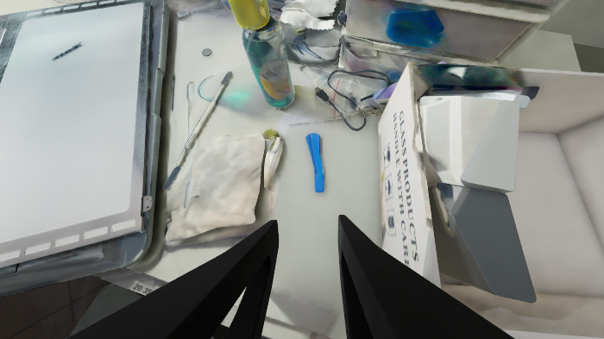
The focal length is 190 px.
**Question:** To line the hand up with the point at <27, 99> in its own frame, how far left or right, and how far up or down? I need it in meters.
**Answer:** 0.346 m left and 0.048 m up

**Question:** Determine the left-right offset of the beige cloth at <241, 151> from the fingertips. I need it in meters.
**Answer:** 0.087 m left

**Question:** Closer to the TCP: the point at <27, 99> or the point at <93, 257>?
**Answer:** the point at <93, 257>

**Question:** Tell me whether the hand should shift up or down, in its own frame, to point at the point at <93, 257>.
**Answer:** down

